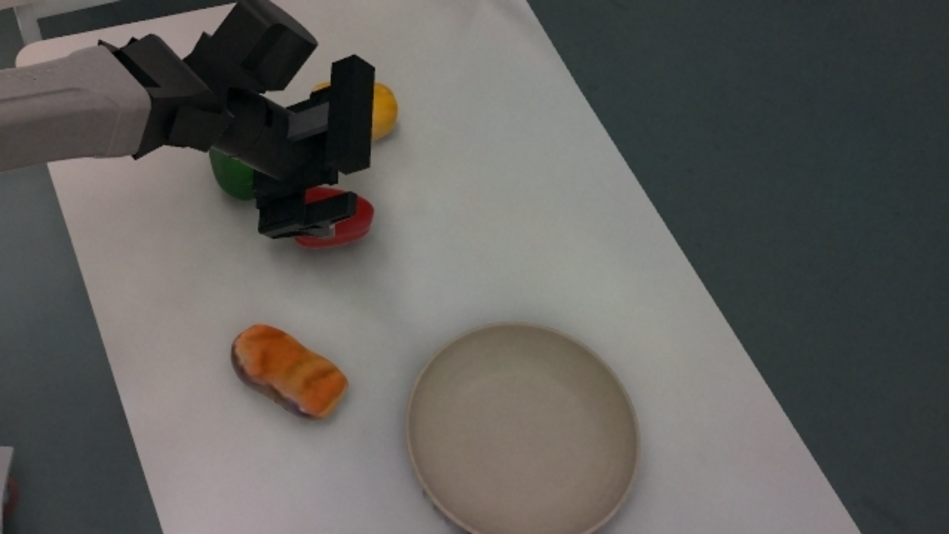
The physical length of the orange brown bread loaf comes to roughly 11 centimeters.
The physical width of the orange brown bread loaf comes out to 6 centimeters.
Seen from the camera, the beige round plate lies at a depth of 96 centimeters.
